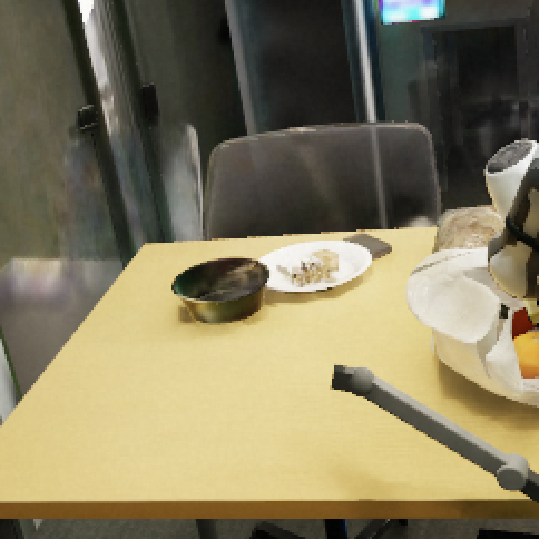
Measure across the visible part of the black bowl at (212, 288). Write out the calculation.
Actual size ≈ 15.7 cm
Edges: (178, 297), (266, 284)
Size in the image = sqrt((266 - 178)^2 + (297 - 284)^2) = 89 px
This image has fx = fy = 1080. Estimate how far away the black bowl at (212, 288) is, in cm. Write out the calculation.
Distance = focal length * actual size / size in the image = 1080 * 15.7 / 89 = 190.5 cm
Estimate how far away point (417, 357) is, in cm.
171.6
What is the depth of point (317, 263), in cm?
207.7
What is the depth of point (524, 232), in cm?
123.4
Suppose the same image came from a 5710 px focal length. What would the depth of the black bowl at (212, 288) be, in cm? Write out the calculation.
Distance = focal length * actual size / size in the image = 5710 * 15.7 / 89 = 1007.3 cm
